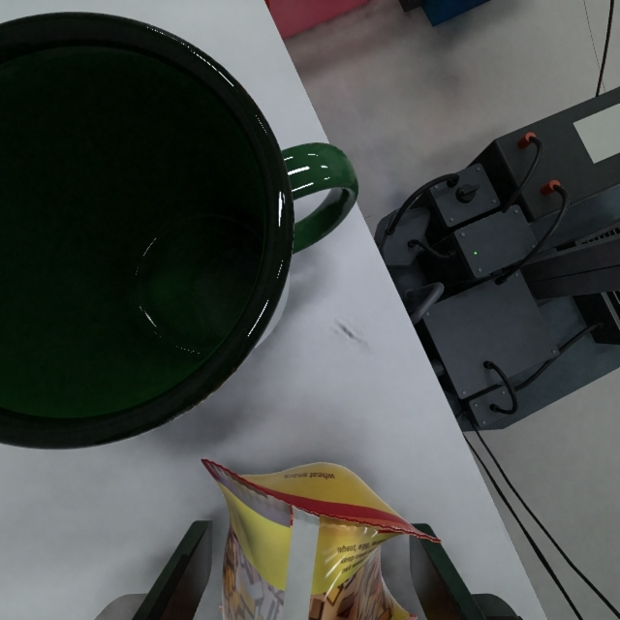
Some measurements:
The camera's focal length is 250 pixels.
Operator: For the log: distance between the surface at (357,588) and the surface at (333,233)? Answer in cm.
Robot: 13.6 cm.
Operator: From this vantage point, how far off is the surface at (333,233)? Answer in cm.
Robot: 13.2 cm.
Operator: For the surface at (254,227) and the surface at (357,588), how much farther from the camera is the first? Answer in cm.
Robot: 5.0 cm.
Operator: Tell me how far it is between the surface at (150,531) and the surface at (27,561). Answer in cm.
Robot: 5.9 cm.
Operator: Is the surface at (117,24) further away from the camera than the surface at (27,561)? (yes/no)
Robot: No.
Operator: Work out which of the surface at (150,531) and the surface at (29,314) is closer to the camera.
Robot: The surface at (29,314).
